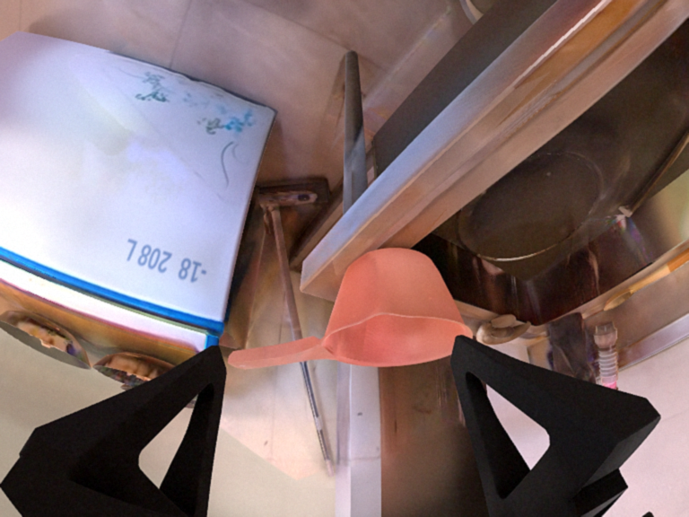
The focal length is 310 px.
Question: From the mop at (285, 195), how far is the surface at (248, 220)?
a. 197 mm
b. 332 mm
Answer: a

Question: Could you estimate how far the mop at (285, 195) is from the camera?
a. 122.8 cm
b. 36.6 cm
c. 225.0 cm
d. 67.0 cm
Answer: a

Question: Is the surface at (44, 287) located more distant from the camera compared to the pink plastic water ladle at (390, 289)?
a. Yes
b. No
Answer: a

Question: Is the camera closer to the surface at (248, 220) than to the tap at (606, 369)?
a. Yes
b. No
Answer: b

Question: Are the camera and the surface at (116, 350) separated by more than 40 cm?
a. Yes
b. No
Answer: a

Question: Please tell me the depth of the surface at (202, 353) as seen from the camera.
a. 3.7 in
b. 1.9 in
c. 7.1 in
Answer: a

